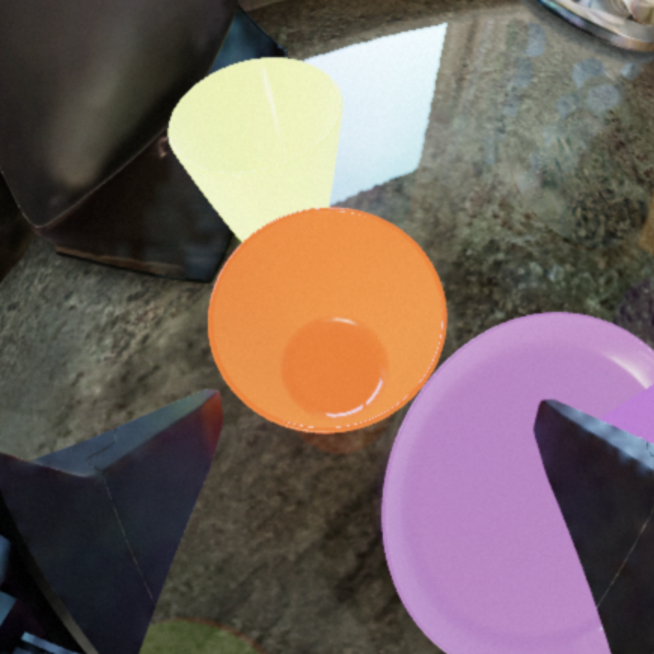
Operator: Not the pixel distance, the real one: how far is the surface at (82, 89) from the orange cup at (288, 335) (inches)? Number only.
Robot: 6.9
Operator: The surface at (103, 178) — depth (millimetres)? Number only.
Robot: 227
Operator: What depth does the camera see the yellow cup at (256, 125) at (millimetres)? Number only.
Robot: 214
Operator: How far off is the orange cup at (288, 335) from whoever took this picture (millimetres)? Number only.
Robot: 210
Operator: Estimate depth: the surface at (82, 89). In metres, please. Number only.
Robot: 0.180
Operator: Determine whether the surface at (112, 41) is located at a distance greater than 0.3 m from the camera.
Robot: no
